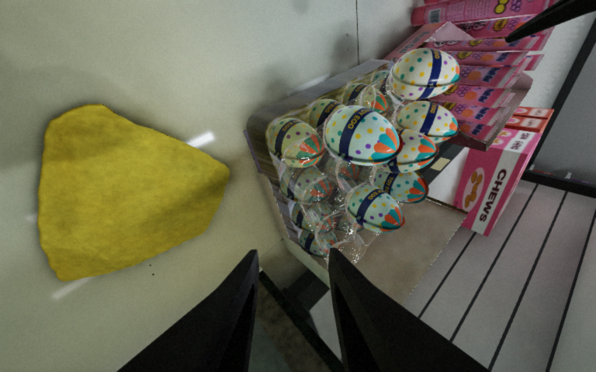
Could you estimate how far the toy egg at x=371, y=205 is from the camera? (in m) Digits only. 0.235
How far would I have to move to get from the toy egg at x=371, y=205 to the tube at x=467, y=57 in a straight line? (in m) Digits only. 0.234
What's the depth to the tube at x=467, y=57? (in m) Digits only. 0.279
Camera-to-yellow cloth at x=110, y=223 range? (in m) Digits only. 0.174
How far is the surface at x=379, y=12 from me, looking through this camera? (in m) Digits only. 0.303
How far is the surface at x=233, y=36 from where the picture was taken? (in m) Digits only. 0.198
